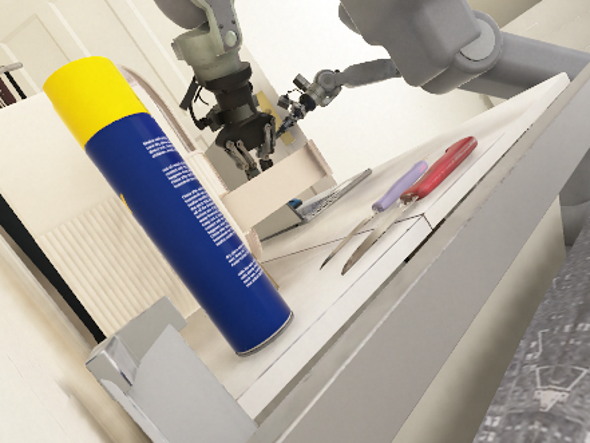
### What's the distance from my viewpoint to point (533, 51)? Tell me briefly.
93.8 cm from the camera.

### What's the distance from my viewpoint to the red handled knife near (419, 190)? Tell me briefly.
40.8 cm from the camera.

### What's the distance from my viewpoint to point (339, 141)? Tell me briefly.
226.6 cm from the camera.

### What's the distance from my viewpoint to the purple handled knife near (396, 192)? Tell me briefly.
48.0 cm from the camera.

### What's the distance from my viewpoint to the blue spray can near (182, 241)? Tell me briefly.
28.3 cm from the camera.

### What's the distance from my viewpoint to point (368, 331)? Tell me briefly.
26.1 cm from the camera.

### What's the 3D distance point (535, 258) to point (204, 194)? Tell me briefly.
About 40.1 cm apart.

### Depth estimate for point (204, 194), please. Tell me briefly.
30.0 cm or so.

